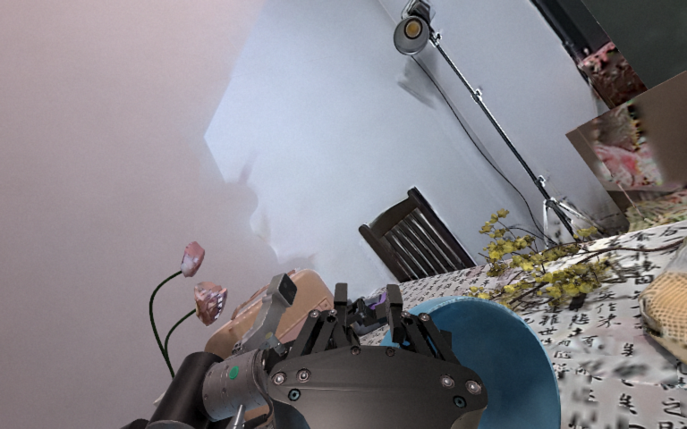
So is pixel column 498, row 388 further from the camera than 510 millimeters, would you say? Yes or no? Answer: no
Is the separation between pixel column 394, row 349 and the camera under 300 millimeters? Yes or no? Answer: yes
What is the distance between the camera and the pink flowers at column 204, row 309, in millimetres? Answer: about 507 millimeters
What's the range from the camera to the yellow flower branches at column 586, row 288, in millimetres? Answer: about 345 millimeters
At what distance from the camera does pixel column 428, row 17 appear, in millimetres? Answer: about 1401 millimeters
